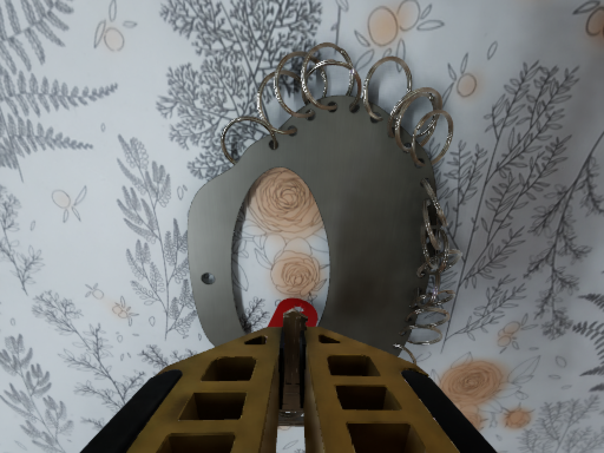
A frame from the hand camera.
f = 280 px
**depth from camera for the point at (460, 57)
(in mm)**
Somewhere near 113 millimetres.

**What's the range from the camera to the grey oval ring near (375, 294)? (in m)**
It's about 0.148 metres away.

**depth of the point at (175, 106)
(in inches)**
4.6 inches or so.

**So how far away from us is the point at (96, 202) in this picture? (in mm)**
About 130 millimetres.

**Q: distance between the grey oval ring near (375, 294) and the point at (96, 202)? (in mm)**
roughly 143 millimetres

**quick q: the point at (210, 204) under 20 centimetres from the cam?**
Yes

